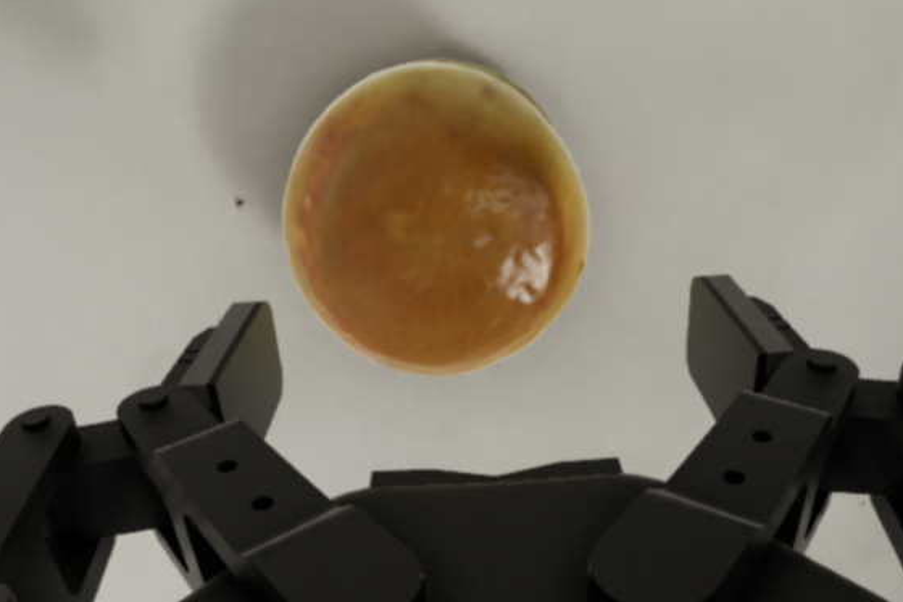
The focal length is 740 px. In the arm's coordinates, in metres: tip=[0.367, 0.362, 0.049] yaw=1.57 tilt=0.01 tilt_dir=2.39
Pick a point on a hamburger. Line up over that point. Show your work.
Hamburger: pixel (421, 273)
Going straight down, the gripper lands at: (477, 270)
Gap right in the image ≈ -0.014 m
Gap up in the image ≈ 0.001 m
Image right, in the arm's axes = (cos(yaw), sin(yaw)) = (cos(1.57), sin(1.57)) = (0.001, 1.000)
Image up, in the arm's axes = (-sin(yaw), cos(yaw)) = (-1.000, 0.001)
Move = gap right × image right + gap up × image up = -0.014 × (0.001, 1.000) + 0.001 × (-1.000, 0.001) = (-0.001, -0.014) m
Target = tip + move = (0.367, 0.362) + (-0.001, -0.014) = (0.366, 0.348) m
Length of the move = √((-0.001)² + (-0.014)²) = 0.014 m
Lined up to begin with (within 0.02 m)? 0.014 < 0.02, so yes
